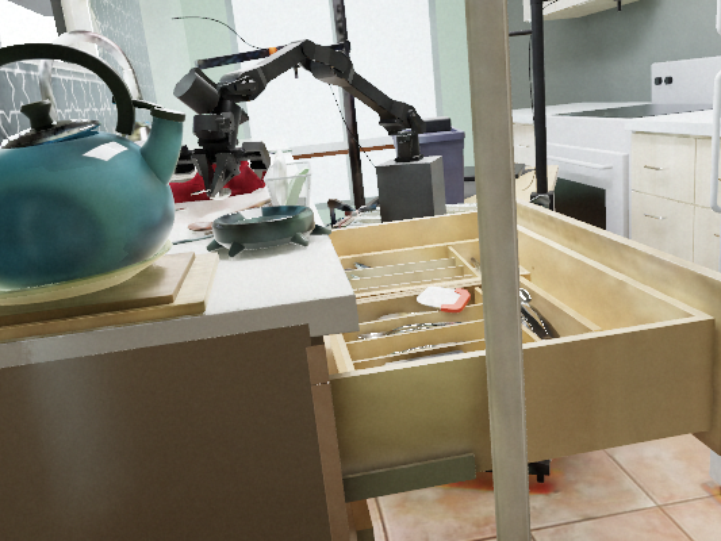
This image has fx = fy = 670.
- the dark teal dish at column 287, row 222 z-depth: 797 mm
- greater camera distance (the surface at column 401, row 215, the kettle lid at column 56, row 130): the surface at column 401, row 215
- true distance the wooden board at column 195, row 286 to the dark teal dish at column 287, row 222: 190 mm
- camera-to-surface at column 537, row 211 distance: 1135 mm
- the wooden board at column 195, row 286 z-depth: 636 mm
